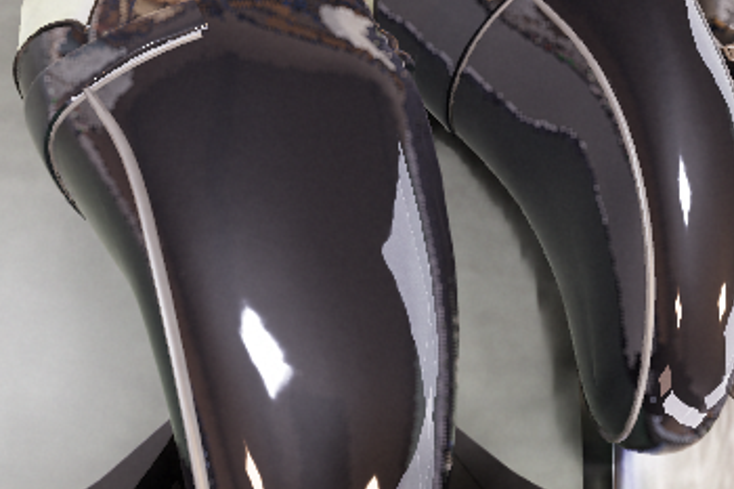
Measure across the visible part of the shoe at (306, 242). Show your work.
True span ≈ 4.9 cm
Endpoints: (138, 304), (444, 192)
Span in pixels = √((444 - 138)² + (304 - 192)²) = 326 px
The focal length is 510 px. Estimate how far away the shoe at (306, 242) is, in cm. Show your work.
Depth = focal length × true span / span in pixels = 510 × 4.9 / 326 = 7.7 cm
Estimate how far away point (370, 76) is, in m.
0.08
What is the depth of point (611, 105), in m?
0.10
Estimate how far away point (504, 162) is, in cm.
15.5
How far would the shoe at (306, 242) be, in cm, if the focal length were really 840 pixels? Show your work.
Depth = focal length × true span / span in pixels = 840 × 4.9 / 326 = 12.6 cm
